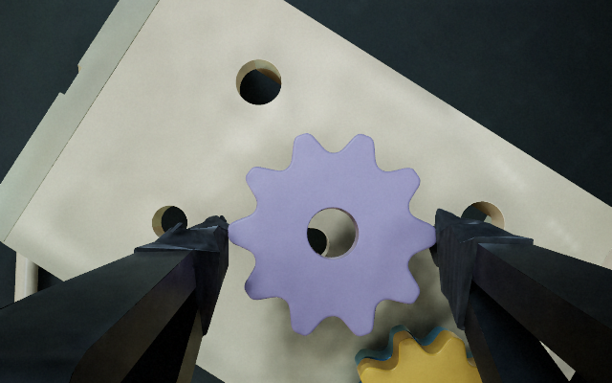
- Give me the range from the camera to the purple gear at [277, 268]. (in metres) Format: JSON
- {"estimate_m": 0.126}
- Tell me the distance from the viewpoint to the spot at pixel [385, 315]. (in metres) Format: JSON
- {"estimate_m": 0.173}
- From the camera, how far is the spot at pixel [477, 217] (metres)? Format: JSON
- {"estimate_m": 0.303}
